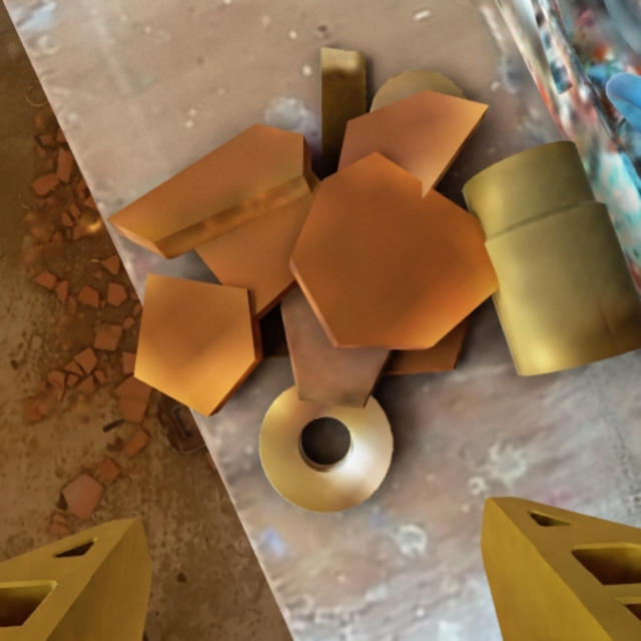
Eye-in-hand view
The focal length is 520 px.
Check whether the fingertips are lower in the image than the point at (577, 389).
yes
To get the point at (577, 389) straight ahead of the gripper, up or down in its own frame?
down
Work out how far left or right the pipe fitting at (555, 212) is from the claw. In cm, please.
7.4 cm right
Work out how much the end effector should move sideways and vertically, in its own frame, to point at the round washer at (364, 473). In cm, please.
1.8 cm right; 4.5 cm down
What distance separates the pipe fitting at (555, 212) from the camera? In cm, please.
about 15.5 cm
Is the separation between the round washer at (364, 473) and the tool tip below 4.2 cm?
no
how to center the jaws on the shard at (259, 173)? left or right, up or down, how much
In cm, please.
1.5 cm left; 4.6 cm up
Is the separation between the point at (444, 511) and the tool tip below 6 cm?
no
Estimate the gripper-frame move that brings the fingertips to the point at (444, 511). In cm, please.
4.8 cm right; 6.7 cm down; 6.9 cm forward
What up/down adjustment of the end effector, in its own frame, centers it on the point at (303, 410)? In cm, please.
2.7 cm down
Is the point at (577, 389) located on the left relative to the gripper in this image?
no
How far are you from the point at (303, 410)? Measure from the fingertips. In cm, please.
about 8.1 cm
